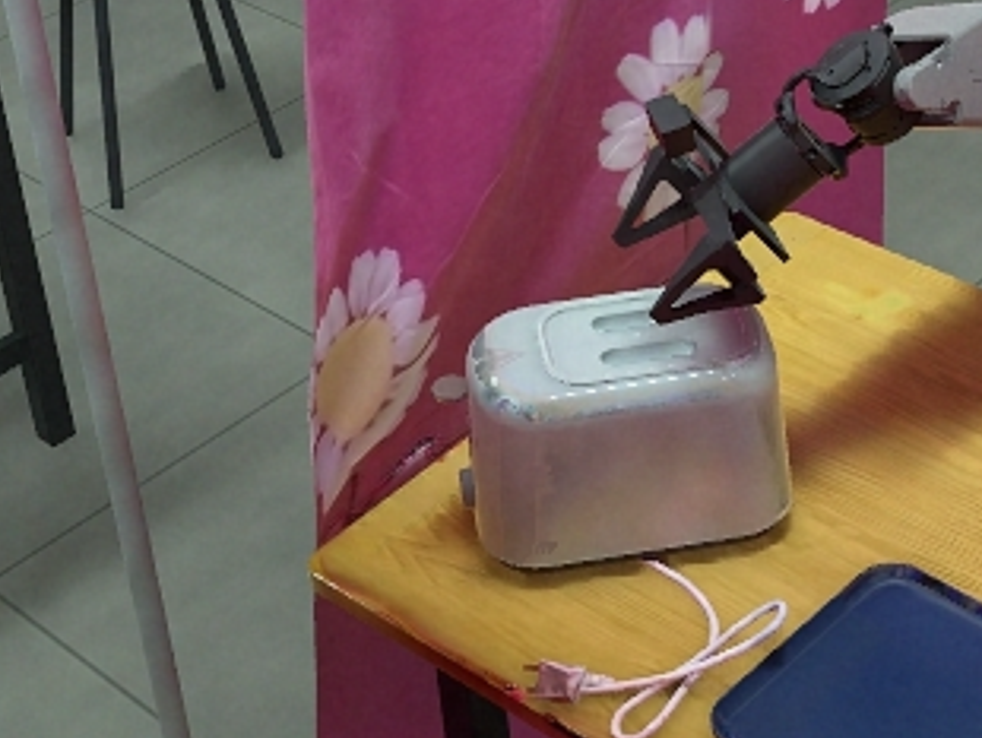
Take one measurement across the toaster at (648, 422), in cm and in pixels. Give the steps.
Real size ~ 23.1 cm
Opposite edges: (469, 451), (782, 401)
Size in pixels = sqrt((782 - 469)**2 + (451 - 401)**2) = 317 px
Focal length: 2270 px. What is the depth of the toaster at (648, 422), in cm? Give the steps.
Distance from the camera = focal length * real size / size in pixels = 2270 * 23.1 / 317 = 165.4 cm
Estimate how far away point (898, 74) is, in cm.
159.2
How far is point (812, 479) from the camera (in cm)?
176.8
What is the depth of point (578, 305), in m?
1.701
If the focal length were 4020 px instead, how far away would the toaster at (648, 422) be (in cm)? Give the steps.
Distance from the camera = focal length * real size / size in pixels = 4020 * 23.1 / 317 = 292.9 cm
